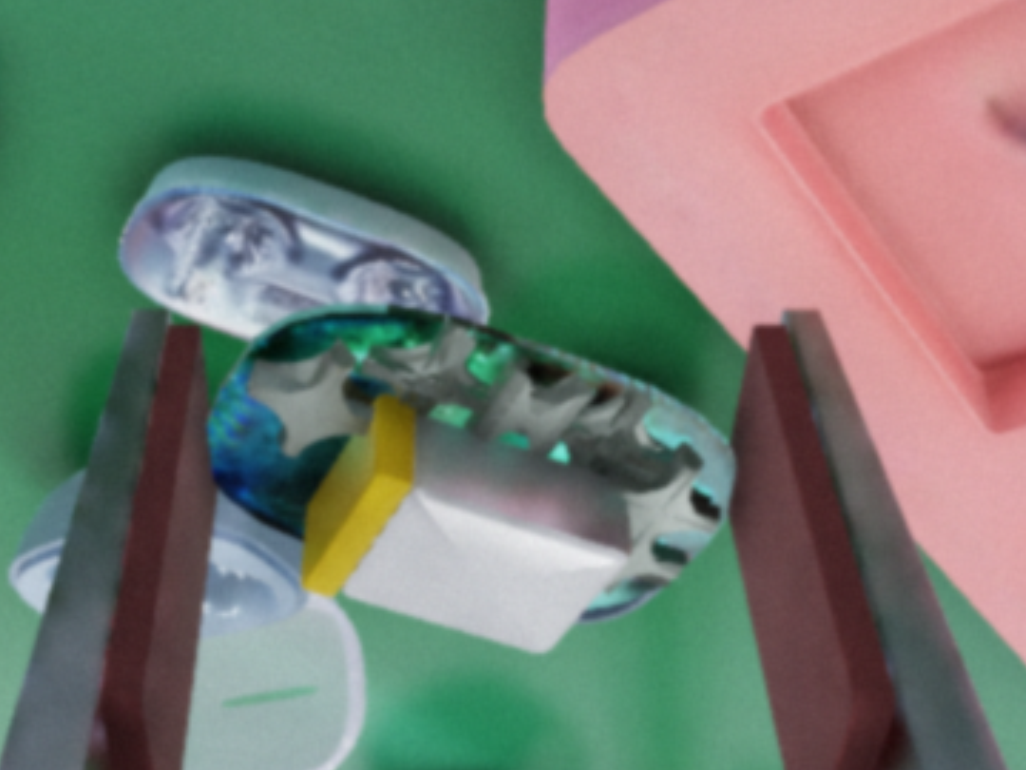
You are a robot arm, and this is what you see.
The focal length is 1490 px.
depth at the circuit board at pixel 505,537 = 13.9 centimeters
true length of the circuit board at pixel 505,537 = 5.4 centimeters
